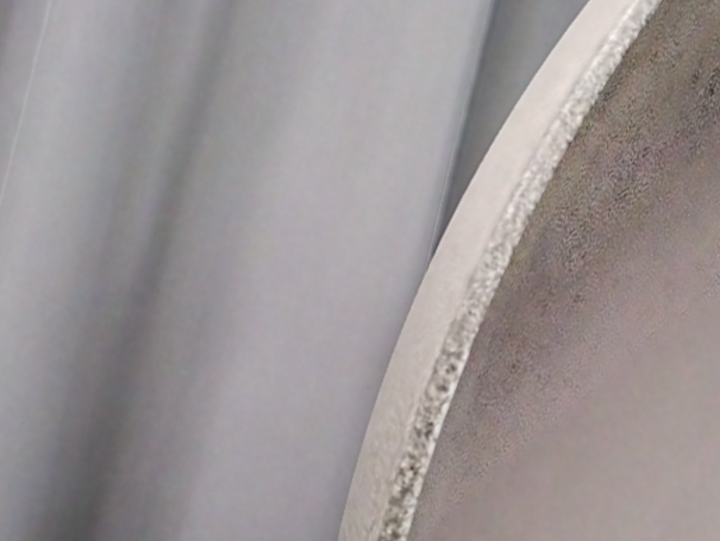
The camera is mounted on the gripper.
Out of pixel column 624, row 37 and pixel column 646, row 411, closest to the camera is pixel column 624, row 37.
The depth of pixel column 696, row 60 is 14.1 cm.
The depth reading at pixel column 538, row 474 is 14.4 cm.
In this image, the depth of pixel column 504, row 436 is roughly 13.9 cm.
